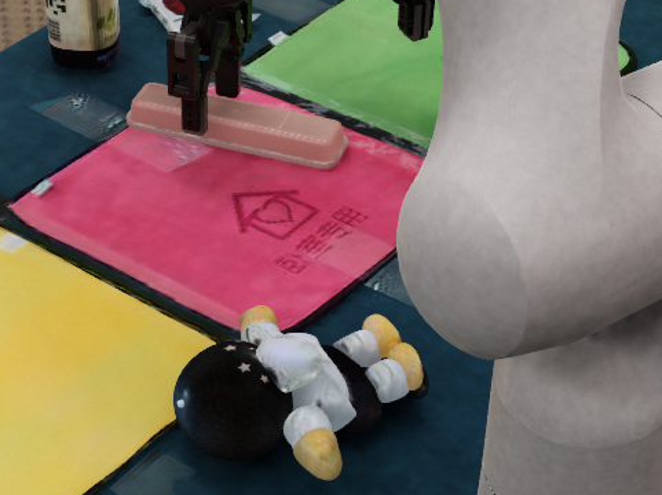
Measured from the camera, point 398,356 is one hundred sixteen centimetres away.
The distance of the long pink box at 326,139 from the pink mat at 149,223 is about eighteen centimetres.
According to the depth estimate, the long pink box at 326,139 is one hundred forty-two centimetres from the camera.
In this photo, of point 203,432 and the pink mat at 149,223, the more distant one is the pink mat at 149,223.
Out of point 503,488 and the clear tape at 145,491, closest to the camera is point 503,488.
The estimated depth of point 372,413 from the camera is one hundred fourteen centimetres.
